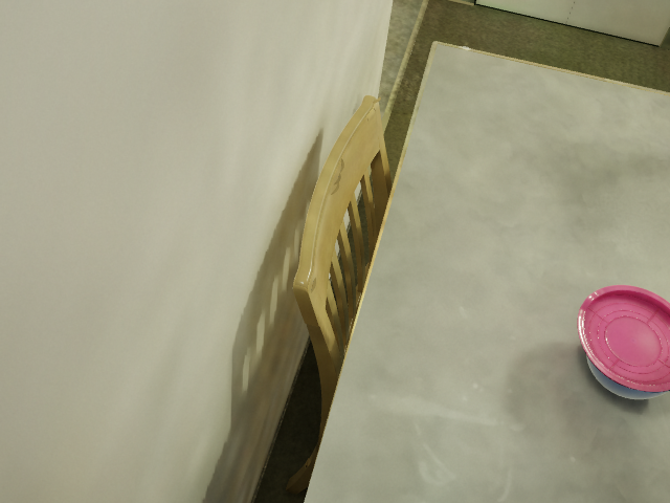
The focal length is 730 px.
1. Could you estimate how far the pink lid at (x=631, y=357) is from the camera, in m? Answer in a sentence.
The pink lid at (x=631, y=357) sits about 1.05 meters away.
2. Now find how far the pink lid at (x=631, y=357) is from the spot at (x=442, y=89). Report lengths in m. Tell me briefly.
Around 0.67 meters.
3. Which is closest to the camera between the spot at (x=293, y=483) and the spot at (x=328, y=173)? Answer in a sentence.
The spot at (x=328, y=173) is closer to the camera.
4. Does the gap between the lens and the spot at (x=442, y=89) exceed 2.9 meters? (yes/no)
no
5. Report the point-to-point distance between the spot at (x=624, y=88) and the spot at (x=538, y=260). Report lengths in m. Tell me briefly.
Best guess: 0.52 meters.
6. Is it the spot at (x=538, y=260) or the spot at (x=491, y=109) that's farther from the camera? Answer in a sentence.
The more distant is the spot at (x=491, y=109).
